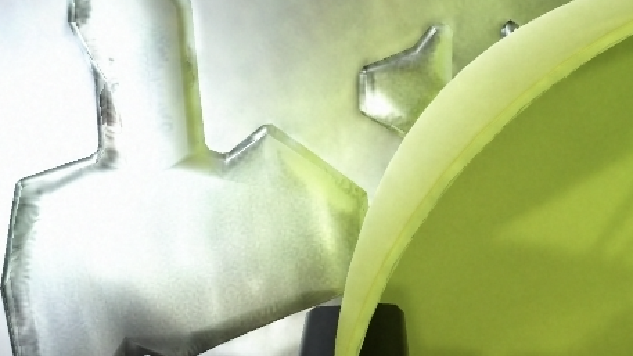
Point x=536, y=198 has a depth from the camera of one hundred forty-six millimetres.
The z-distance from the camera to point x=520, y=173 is one hundred forty-four millimetres.
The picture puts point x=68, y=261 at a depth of one hundred forty-seven millimetres.
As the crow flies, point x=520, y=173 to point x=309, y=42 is forty-two millimetres.
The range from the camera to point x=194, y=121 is one hundred forty-four millimetres.
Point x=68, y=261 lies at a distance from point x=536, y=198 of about eighty millimetres.
